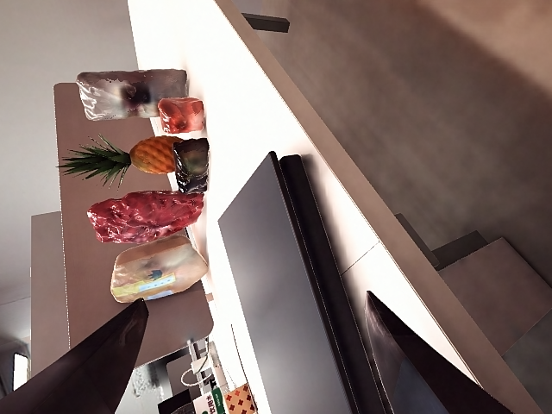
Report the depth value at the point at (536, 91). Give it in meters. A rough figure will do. Roughly 0.61 m.
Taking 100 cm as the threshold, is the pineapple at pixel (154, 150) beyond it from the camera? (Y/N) N.
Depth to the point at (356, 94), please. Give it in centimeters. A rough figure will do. Roughly 110 cm.
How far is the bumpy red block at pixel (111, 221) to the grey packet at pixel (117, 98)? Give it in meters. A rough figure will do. Roughly 0.22 m.
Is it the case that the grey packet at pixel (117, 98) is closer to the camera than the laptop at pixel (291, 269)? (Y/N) N.
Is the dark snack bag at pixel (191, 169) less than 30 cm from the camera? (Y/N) N.
